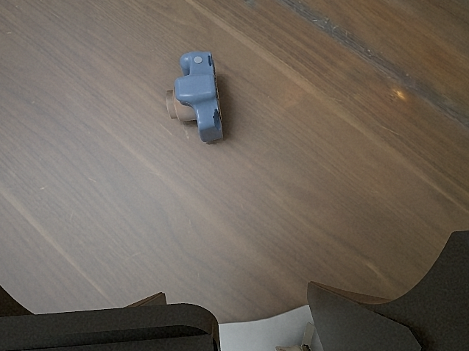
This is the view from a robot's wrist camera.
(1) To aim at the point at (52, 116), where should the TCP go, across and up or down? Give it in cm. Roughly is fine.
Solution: left: 19 / up: 5
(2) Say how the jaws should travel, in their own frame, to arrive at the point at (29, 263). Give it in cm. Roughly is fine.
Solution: left: 19 / down: 7 / forward: 10
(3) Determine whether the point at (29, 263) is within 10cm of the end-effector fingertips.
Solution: No.
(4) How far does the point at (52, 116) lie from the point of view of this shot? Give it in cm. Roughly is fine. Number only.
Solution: 29
